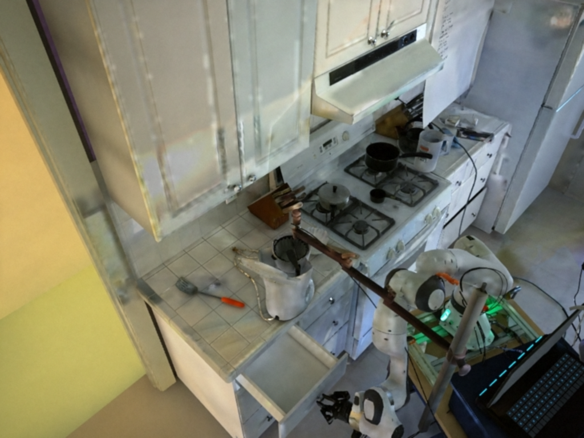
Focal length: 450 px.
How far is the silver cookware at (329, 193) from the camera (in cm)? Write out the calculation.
Real size ~ 15.6 cm
Edges: (318, 193), (349, 193)
Apparent size = 349 - 318 = 31 px
Depth = focal length * real size / apparent size = 450 * 15.6 / 31 = 226.5 cm
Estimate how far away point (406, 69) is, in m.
1.928
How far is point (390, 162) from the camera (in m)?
2.394
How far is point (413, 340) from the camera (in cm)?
178.9
